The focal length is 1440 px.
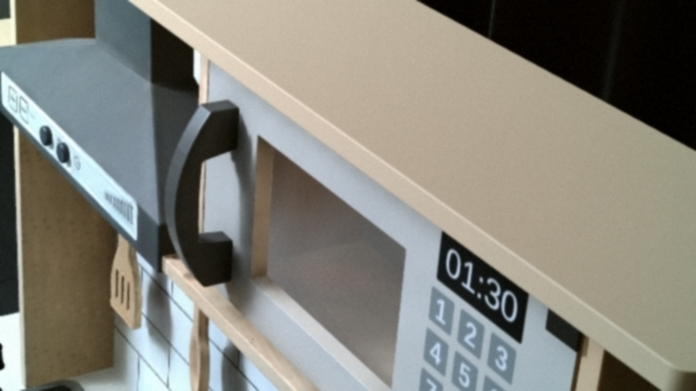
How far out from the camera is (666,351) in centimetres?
44.4

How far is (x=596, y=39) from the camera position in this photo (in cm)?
165.5

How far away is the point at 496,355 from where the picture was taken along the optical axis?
0.53 metres

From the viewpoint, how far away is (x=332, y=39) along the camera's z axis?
2.214 ft

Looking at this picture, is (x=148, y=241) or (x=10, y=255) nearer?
(x=148, y=241)

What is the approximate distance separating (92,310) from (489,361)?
62.6 centimetres

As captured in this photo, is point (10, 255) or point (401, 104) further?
point (10, 255)

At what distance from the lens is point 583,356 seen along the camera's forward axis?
1.594 feet

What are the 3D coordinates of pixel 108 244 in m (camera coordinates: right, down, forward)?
(-0.181, 0.037, 1.089)

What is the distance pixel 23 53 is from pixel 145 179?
192 millimetres

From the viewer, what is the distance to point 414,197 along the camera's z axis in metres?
0.54

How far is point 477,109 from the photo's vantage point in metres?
0.61

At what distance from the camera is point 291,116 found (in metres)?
0.61

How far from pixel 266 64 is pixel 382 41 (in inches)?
2.60

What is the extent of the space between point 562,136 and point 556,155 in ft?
0.07

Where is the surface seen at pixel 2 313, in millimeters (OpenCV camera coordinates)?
(-542, 185, 2260)

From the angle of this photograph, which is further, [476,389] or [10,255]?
[10,255]
